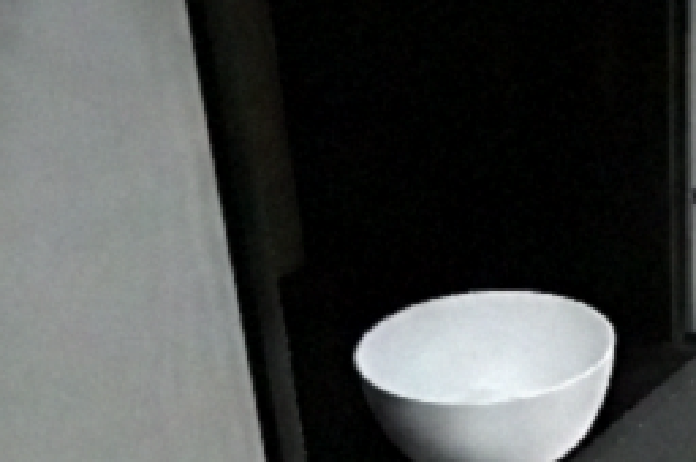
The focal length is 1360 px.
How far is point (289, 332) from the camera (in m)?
0.751
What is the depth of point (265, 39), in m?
0.770
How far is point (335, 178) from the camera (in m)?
0.794
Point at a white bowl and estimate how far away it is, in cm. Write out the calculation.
Position in the image: (501, 414)
Endpoints: (361, 384), (609, 384)
Size in the image = 609 - 361 = 248 px
Actual size: about 10.7 cm
Depth = focal length * actual size / size in the image = 1360 * 10.7 / 248 = 58.7 cm
